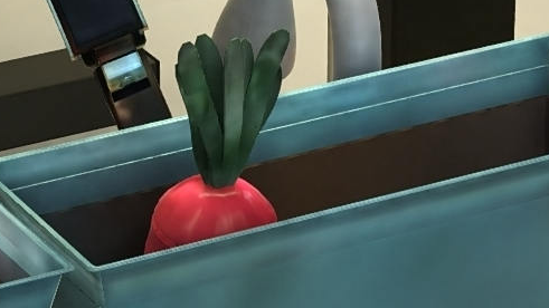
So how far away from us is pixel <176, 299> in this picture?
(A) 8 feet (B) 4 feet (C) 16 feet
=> B
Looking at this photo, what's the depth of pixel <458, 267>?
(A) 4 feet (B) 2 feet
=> A
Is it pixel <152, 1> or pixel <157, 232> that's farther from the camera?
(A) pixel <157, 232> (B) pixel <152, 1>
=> B
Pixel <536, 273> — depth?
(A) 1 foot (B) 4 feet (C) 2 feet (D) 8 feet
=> B
